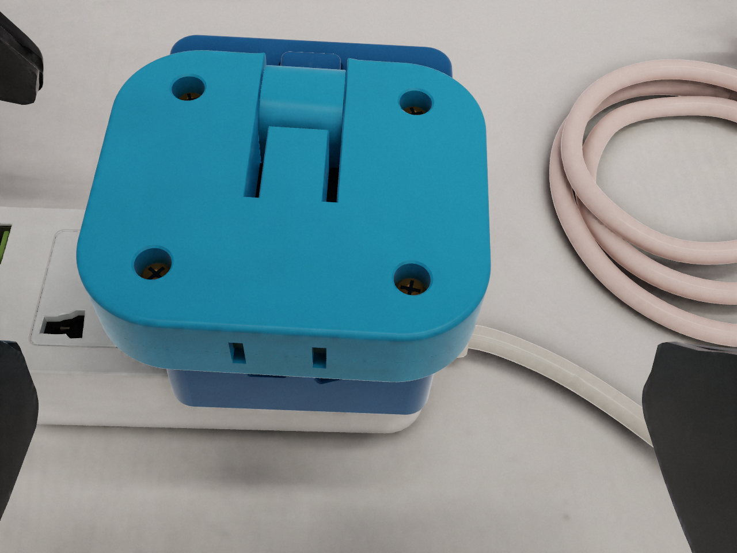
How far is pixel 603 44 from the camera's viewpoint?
1.054ft

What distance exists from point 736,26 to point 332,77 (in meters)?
0.234

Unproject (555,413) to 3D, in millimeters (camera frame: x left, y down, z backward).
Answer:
(-52, 38, -241)

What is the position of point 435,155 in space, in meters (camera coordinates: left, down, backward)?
(-0.011, -0.020, -0.147)

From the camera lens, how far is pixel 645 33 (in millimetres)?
325

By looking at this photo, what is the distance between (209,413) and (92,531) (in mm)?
41

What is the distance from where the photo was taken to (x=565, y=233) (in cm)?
27.4

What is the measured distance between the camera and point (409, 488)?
228mm

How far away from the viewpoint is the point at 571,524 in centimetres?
22.5

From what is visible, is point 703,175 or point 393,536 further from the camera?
point 703,175

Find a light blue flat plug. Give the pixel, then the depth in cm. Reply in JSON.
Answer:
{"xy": [332, 250], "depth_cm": 13.7}

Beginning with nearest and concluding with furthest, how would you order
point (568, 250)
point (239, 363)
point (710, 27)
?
1. point (239, 363)
2. point (568, 250)
3. point (710, 27)

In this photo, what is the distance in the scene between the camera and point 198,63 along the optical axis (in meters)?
0.156

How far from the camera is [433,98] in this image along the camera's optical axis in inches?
6.06

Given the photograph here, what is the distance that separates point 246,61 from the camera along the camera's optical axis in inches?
6.16

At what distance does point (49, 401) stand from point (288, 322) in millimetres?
117

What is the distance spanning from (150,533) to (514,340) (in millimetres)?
107

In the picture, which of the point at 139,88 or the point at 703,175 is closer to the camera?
the point at 139,88
